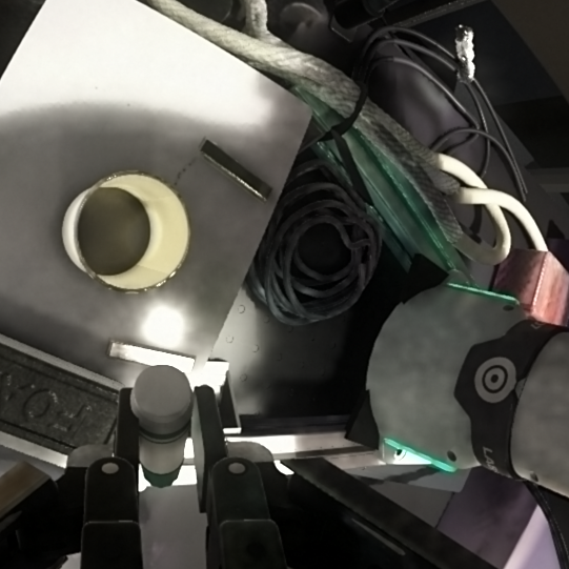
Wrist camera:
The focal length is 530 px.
the marker seen at (x=166, y=401) depth (from camera) (millimeters): 137
depth to the grey cable coil seen at (x=339, y=184) (millimeters): 442
the dark grey block seen at (x=34, y=378) distance to camera (millimeters): 269
